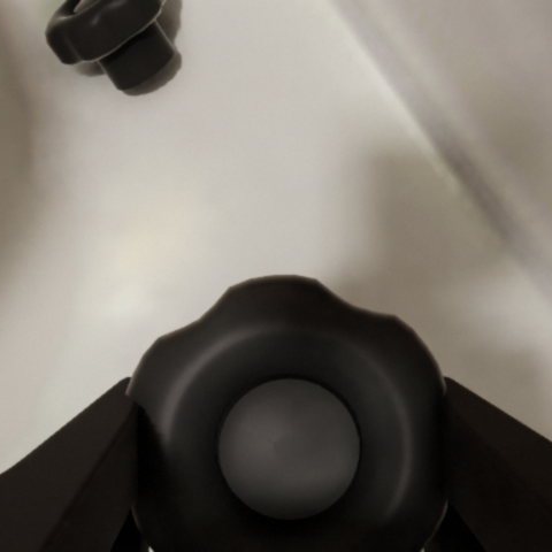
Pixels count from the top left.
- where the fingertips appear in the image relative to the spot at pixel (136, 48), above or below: Below.
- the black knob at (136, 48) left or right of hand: Left.
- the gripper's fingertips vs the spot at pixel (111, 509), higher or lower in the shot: Higher.
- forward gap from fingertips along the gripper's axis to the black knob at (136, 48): 16.1cm.
